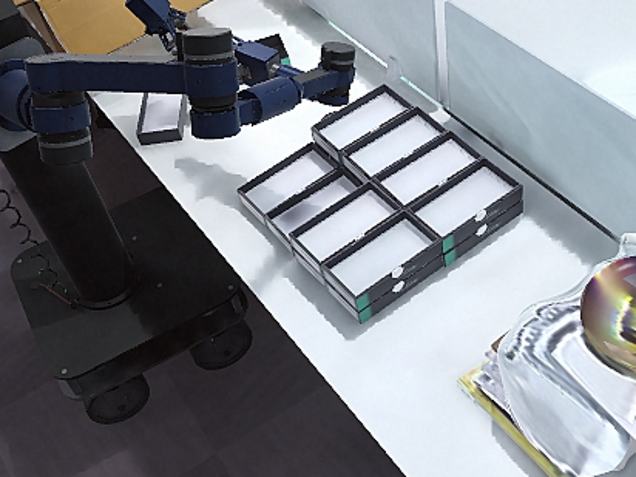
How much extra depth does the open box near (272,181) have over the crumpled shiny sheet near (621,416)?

approximately 0.64 m

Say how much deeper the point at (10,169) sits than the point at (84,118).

approximately 0.48 m

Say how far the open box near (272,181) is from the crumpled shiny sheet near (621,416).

approximately 0.91 m

